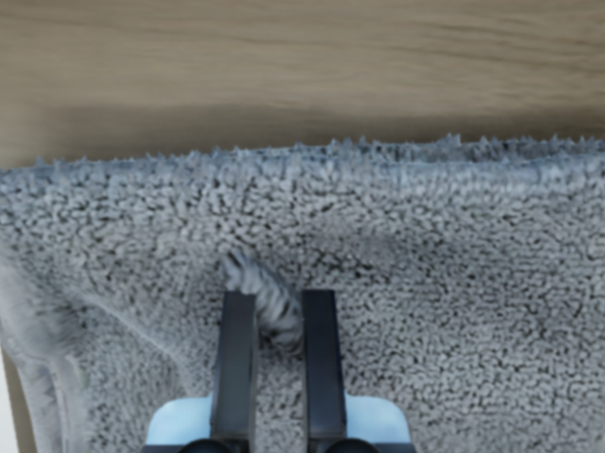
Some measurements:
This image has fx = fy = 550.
- the surface at (497, 224) camera distance: 13 centimetres.
- deeper of the surface at (220, 369) and the surface at (512, 314): The surface at (512, 314).
- the surface at (286, 196) camera distance: 13 centimetres.
- Euclidean the surface at (435, 386)–the surface at (286, 196): 7 centimetres.
- measured distance the surface at (49, 66) to the surface at (270, 213): 7 centimetres.
- est. distance the surface at (512, 314) to the surface at (220, 369): 8 centimetres.
- the surface at (49, 66) camera range: 14 centimetres.
- the surface at (435, 386) camera depth: 15 centimetres.
